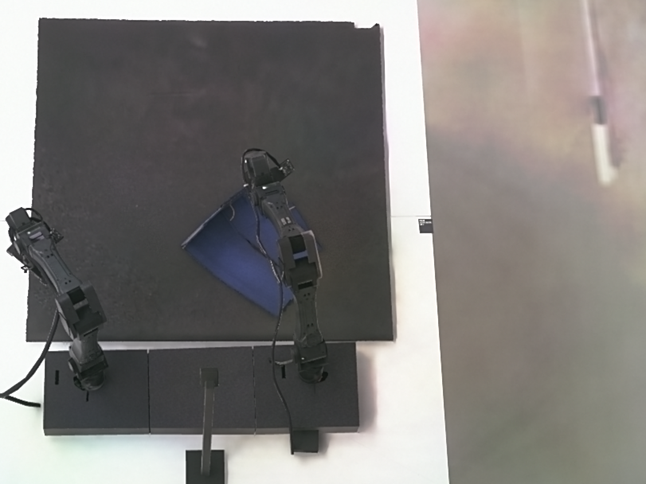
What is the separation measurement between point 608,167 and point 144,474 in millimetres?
2100

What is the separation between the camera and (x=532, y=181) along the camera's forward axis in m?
5.511

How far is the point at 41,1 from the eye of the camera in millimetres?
4814

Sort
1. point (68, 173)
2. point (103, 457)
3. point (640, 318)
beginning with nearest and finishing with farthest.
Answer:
point (103, 457) < point (68, 173) < point (640, 318)

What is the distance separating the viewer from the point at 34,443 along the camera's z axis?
13.992 feet

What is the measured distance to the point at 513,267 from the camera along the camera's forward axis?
17.633 ft

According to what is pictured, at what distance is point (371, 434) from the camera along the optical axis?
4349mm

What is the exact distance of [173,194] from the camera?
4577 millimetres

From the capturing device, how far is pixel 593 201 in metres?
5.499

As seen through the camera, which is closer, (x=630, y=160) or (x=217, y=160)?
(x=217, y=160)

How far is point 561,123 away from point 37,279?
6.642 feet

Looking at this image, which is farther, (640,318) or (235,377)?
(640,318)

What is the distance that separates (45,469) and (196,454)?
38.9 cm

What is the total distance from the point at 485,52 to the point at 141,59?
145.0 centimetres

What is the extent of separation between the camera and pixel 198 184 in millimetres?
4596

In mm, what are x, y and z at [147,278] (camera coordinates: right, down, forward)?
(-473, 98, 4467)

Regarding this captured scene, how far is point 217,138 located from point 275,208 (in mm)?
586

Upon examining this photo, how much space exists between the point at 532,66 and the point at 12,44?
6.143 feet

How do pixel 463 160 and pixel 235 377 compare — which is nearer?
pixel 235 377

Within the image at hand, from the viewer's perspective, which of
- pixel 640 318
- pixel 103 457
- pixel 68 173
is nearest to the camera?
pixel 103 457

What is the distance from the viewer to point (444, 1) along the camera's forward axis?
5.777 m

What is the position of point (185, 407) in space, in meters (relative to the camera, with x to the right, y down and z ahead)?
(-0.356, 0.427, 4.281)

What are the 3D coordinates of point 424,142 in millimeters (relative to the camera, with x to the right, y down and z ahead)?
(291, -283, 4722)
